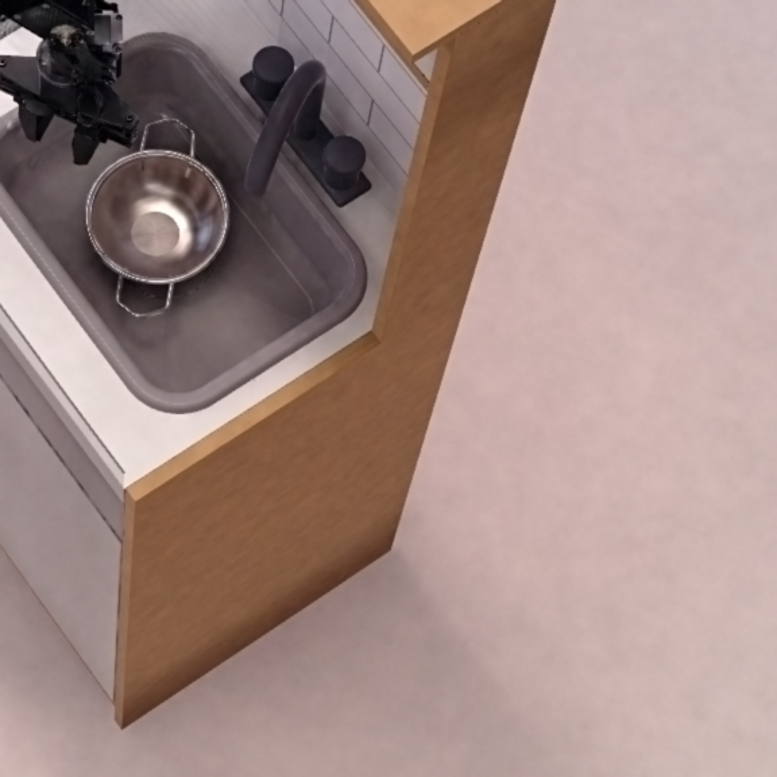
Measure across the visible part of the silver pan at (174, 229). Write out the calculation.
True size ≈ 9.8 cm
Edge pixels: (103, 170), (207, 266)
Apparent size = √((207 − 103)² + (266 − 170)²) = 142 px
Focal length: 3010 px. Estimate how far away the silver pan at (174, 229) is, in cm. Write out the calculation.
Depth = focal length × true size ÷ apparent size = 3010 × 9.8 ÷ 142 = 207.7 cm
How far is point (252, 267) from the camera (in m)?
2.033
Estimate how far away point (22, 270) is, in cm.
196.3
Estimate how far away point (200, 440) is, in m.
1.925
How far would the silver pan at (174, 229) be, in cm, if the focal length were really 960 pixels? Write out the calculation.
Depth = focal length × true size ÷ apparent size = 960 × 9.8 ÷ 142 = 66.3 cm
